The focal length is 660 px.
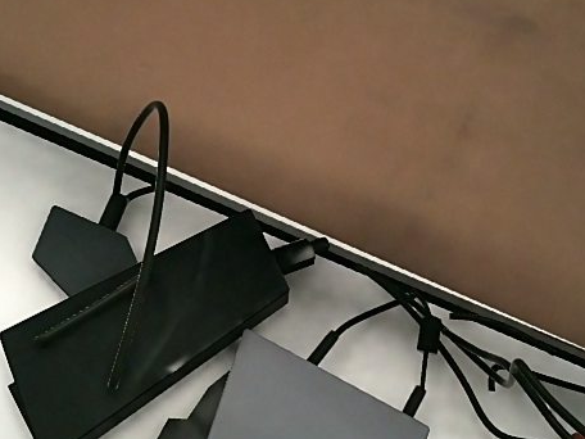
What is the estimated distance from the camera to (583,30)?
0.688m

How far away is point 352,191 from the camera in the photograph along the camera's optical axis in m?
0.586

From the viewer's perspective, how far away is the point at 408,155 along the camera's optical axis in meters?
0.606

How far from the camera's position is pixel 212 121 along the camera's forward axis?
2.022ft

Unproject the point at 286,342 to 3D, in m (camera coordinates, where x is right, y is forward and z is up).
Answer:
(-0.005, 0.533, -0.097)

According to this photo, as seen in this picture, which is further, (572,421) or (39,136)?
(39,136)

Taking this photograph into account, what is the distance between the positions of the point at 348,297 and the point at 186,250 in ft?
0.459

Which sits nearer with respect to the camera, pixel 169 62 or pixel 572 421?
pixel 572 421

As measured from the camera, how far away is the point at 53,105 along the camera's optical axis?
0.618 m

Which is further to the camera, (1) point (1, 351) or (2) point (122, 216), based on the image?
(2) point (122, 216)

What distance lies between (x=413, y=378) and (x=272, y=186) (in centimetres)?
19.9

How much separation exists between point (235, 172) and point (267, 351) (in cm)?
17.5

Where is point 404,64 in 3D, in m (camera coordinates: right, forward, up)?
(0.112, 0.657, 0.155)

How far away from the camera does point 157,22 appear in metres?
0.672

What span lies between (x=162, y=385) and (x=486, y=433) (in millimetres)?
244

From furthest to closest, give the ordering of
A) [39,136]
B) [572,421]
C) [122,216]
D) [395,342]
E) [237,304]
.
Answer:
[39,136] → [122,216] → [395,342] → [237,304] → [572,421]

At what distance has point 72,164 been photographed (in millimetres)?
602

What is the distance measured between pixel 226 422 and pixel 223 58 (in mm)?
356

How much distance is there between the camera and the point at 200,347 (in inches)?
18.84

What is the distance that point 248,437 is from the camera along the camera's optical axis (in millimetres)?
459

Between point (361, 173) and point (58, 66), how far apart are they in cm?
31.5

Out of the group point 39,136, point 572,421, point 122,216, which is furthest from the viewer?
point 39,136

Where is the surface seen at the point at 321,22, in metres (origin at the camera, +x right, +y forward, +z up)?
(0.030, 0.680, 0.205)
